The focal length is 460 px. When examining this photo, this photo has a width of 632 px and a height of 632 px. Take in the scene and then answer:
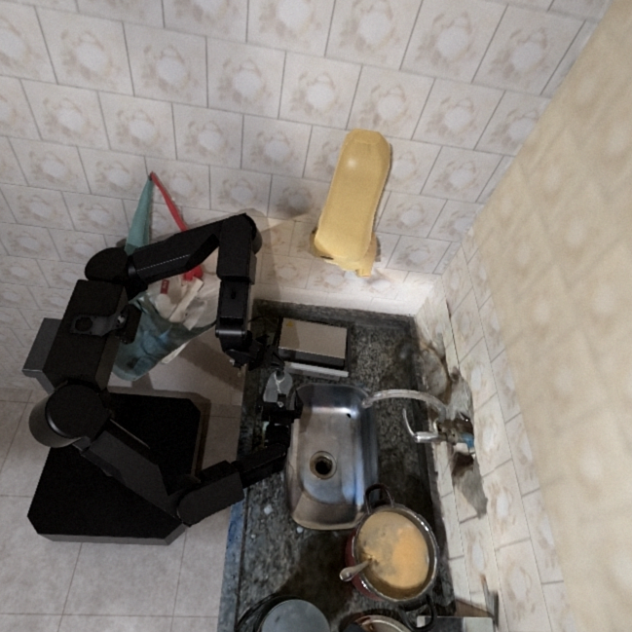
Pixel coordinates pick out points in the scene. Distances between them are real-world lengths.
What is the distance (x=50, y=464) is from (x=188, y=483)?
1.18 m

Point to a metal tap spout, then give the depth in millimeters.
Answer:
[421,395], 1185 millimeters

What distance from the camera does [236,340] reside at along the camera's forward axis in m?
1.21

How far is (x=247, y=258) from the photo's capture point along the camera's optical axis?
119.0cm

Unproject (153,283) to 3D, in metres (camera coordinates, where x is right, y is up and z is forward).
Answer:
(-0.505, 0.100, 1.443)

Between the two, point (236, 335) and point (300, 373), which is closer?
point (236, 335)

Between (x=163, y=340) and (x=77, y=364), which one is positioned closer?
(x=77, y=364)

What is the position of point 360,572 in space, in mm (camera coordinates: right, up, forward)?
(112, -637, 1179)

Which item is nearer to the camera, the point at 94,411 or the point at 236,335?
the point at 94,411

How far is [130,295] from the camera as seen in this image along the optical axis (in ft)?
4.17

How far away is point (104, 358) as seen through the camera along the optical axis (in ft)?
3.63

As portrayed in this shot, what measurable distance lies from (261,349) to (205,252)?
1.008 feet

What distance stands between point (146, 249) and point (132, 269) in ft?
0.21

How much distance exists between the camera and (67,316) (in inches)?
43.97

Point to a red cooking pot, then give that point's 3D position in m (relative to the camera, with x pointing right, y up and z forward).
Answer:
[397, 535], at (0.222, -0.594, 1.281)

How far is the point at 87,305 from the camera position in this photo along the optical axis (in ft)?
3.74

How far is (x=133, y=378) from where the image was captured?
1.64 metres

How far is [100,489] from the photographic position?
1981mm

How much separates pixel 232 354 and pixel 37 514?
129.5 cm
